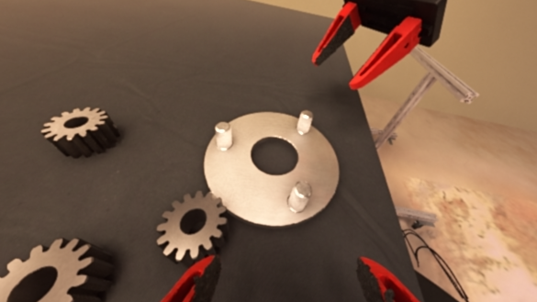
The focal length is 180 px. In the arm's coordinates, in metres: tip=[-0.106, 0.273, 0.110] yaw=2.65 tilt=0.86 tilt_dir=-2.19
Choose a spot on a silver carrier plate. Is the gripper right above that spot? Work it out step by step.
Silver carrier plate: pixel (314, 189)
Where the gripper would land: (272, 289)
Error right in the picture ~ 0.035 m
Error up in the picture ~ 0.069 m
Picture right, in the arm's axes = (cos(yaw), sin(yaw)) = (cos(2.65), sin(2.65)) = (-0.882, 0.472)
Picture up, in the arm's axes = (-sin(yaw), cos(yaw)) = (-0.472, -0.882)
Move = error right * picture right + error up * picture up = 0.035 * (-0.882, 0.472) + 0.069 * (-0.472, -0.882) = (-0.063, -0.044) m
New position = tip + move = (-0.106, 0.273) + (-0.063, -0.044) = (-0.169, 0.229) m
Length of the move = sqrt((-0.063)**2 + (-0.044)**2) = 0.077 m
Lined up (within 0.02 m)? 0.077 >= 0.02, so no
